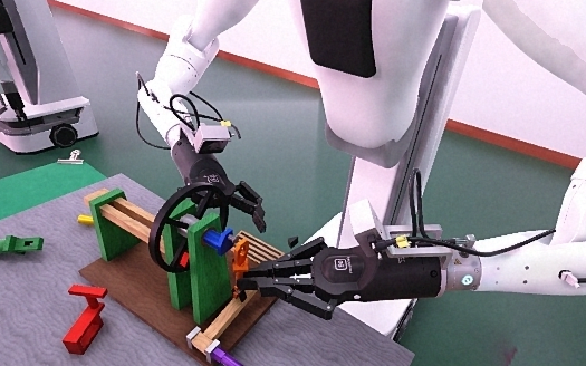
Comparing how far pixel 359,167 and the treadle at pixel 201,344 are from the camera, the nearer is the treadle at pixel 201,344.
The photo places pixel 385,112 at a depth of 0.733 metres.
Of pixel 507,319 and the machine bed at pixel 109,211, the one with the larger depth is pixel 507,319.
